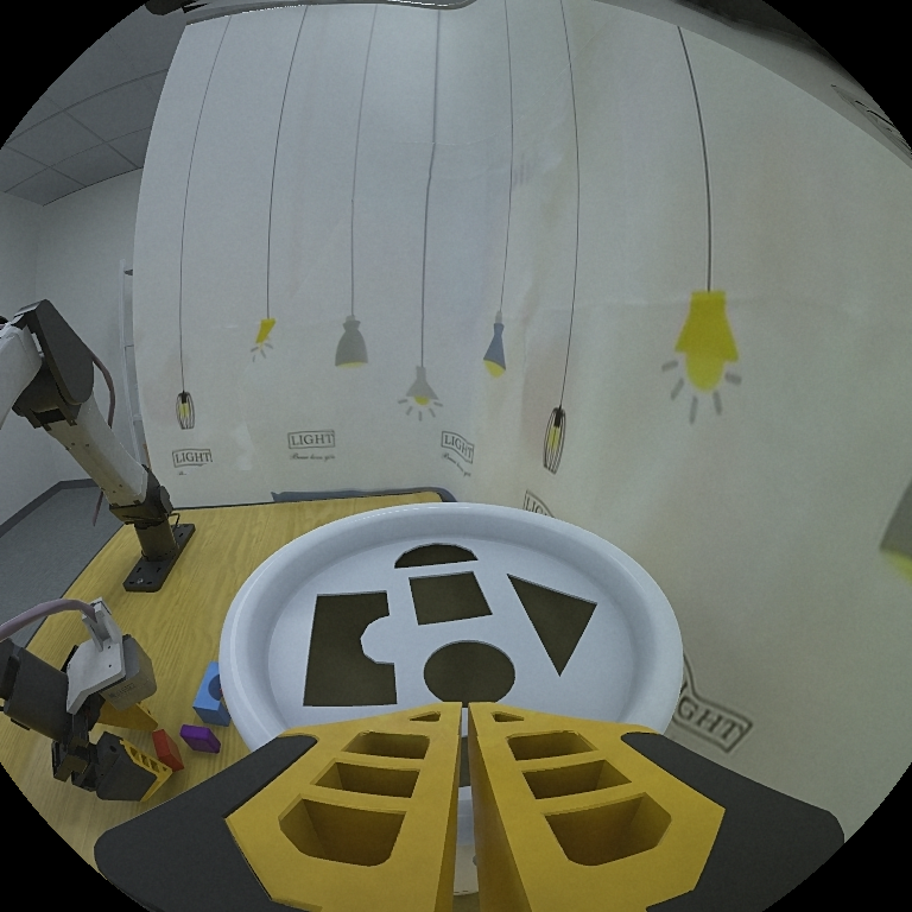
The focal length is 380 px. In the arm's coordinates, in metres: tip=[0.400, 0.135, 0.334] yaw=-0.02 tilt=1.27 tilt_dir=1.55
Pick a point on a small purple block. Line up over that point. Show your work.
Small purple block: pixel (203, 741)
Going straight down, the gripper lands at: (453, 874)
Error right in the image: about -0.209 m
Error up in the image: about 0.069 m
Image right, in the arm's axes = (cos(yaw), sin(yaw)) = (cos(-0.02), sin(-0.02)) = (1.000, -0.020)
Image up, in the arm's axes = (-sin(yaw), cos(yaw)) = (0.020, 1.000)
Move = error right * image right + error up * image up = -0.209 * (1.000, -0.020) + 0.069 * (0.020, 1.000) = (-0.208, 0.073) m
Goal = tip + move = (0.400, 0.135) + (-0.208, 0.073) = (0.192, 0.208) m
Length of the move = sqrt((-0.208)^2 + 0.073^2) = 0.220 m
Lined up to begin with (within 0.02 m)? 0.220 >= 0.02, so no
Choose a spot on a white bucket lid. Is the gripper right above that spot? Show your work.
White bucket lid: pixel (264, 675)
Going straight down, the gripper lands at: (453, 874)
Error right in the image: about -0.070 m
Error up in the image: about 0.033 m
Image right, in the arm's axes = (cos(yaw), sin(yaw)) = (cos(-0.02), sin(-0.02)) = (1.000, -0.020)
Image up, in the arm's axes = (-sin(yaw), cos(yaw)) = (0.020, 1.000)
Move = error right * image right + error up * image up = -0.070 * (1.000, -0.020) + 0.033 * (0.020, 1.000) = (-0.069, 0.034) m
Goal = tip + move = (0.400, 0.135) + (-0.069, 0.034) = (0.331, 0.169) m
Length of the move = sqrt((-0.069)^2 + 0.034^2) = 0.077 m
Lined up (within 0.02 m)? 0.077 >= 0.02, so no
